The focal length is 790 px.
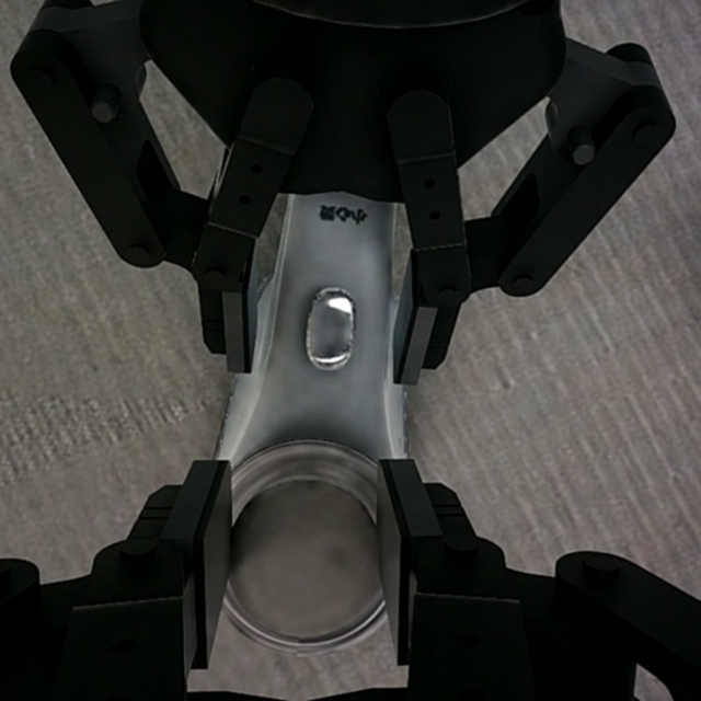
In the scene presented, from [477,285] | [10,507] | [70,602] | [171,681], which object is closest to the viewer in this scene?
[171,681]

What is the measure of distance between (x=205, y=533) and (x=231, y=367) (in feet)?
0.366

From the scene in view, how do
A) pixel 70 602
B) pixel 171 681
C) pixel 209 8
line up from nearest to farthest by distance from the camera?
1. pixel 171 681
2. pixel 70 602
3. pixel 209 8

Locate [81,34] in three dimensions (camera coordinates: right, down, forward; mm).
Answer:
(-53, -63, 156)

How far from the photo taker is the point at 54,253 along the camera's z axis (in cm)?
29.0

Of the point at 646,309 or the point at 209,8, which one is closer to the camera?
the point at 209,8

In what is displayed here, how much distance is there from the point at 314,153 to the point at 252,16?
3.2 centimetres

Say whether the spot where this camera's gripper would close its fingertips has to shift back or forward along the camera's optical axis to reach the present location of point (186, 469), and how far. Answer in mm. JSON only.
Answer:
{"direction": "forward", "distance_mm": 139}

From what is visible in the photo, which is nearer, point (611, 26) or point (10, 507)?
point (10, 507)

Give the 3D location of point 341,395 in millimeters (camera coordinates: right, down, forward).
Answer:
(-2, 12, 210)

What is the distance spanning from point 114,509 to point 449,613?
0.735 feet

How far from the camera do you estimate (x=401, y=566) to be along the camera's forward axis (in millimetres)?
120

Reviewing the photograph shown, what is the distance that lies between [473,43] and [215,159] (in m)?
0.165

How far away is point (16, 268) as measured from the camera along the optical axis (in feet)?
0.950

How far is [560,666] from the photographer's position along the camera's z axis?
0.105m

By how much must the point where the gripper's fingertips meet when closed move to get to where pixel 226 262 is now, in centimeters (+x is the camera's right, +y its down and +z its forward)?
(-2.2, -5.4, 4.3)

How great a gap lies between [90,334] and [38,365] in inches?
0.85

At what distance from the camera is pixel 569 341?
29.9 cm

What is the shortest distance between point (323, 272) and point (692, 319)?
0.166 meters

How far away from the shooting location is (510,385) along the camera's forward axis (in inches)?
11.69

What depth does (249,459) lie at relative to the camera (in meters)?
0.196

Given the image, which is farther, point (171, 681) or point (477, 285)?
point (477, 285)

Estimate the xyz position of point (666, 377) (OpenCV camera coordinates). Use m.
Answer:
(0.120, 0.010, 0.300)

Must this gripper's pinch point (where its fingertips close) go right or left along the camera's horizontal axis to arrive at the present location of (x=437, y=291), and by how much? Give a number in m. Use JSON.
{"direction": "right", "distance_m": 0.031}

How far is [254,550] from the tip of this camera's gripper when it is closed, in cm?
1.2

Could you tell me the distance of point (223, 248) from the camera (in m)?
0.190

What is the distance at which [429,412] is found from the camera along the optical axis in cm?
29.5
